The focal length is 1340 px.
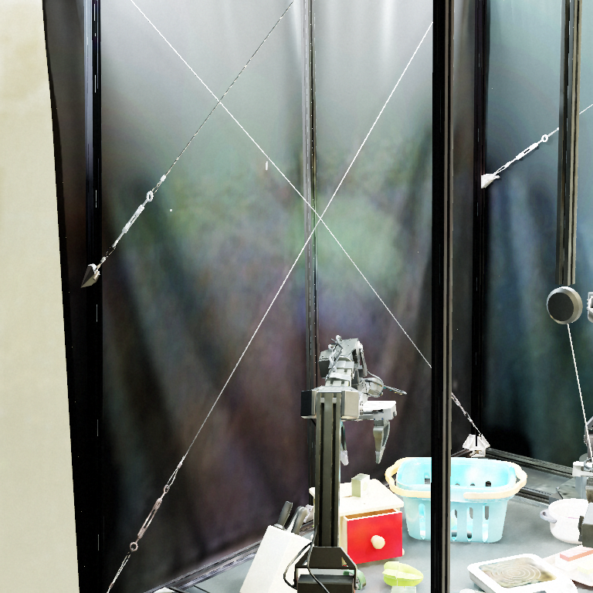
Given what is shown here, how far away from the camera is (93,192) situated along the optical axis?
2238mm

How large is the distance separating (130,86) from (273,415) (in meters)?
0.759

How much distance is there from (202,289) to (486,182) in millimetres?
899

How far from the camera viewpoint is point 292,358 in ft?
8.970

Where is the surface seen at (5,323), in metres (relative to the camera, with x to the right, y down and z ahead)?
(-0.676, 0.064, 3.110)

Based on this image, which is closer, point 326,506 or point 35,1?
point 326,506

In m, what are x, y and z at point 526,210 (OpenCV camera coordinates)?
(0.528, -0.197, 3.068)

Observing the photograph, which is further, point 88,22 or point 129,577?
point 129,577

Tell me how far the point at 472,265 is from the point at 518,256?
128mm

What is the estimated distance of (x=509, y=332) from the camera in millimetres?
3163

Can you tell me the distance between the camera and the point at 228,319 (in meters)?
2.576

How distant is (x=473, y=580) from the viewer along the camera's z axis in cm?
252.0

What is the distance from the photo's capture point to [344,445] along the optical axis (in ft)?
8.642

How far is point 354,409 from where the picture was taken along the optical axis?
2242mm

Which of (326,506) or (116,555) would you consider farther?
(116,555)

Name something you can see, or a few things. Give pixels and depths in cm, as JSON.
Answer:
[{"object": "blue basket", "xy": [494, 472], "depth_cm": 283.2}]

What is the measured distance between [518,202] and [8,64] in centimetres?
120.3

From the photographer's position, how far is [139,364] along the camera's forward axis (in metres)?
2.415
